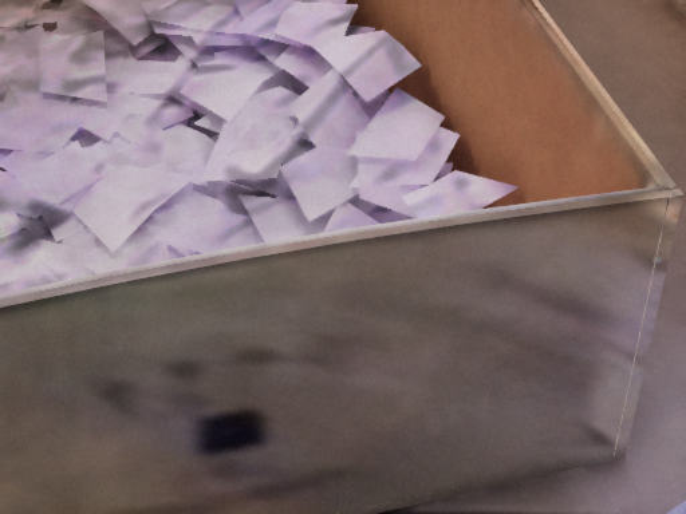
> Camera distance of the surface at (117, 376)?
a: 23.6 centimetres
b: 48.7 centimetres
a
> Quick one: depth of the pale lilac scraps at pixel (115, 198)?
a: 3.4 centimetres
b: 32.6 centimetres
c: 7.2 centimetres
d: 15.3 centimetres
b
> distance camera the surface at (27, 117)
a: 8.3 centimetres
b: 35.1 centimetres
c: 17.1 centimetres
b
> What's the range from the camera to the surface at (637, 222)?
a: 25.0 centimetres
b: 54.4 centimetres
a
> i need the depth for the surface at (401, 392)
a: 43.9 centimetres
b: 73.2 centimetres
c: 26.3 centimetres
c
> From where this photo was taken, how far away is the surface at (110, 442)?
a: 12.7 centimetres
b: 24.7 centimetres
b
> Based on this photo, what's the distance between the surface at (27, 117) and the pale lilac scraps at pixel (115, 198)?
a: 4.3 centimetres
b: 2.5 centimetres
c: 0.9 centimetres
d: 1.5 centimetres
a
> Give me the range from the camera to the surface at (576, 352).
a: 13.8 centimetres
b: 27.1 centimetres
b
